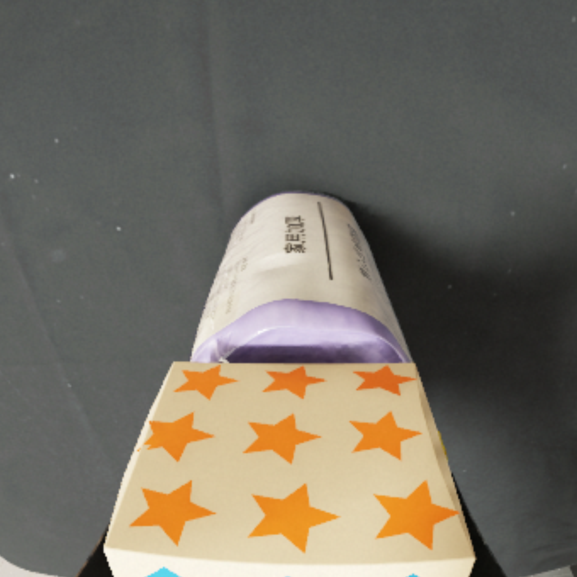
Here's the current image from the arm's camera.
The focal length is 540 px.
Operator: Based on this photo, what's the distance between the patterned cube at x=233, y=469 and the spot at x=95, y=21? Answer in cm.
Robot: 19.8
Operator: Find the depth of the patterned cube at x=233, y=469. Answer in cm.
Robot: 8.9
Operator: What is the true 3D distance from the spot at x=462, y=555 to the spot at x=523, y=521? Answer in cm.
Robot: 30.8
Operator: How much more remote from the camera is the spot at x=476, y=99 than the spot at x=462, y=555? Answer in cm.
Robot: 13.9
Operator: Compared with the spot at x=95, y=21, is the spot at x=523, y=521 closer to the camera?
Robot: No.
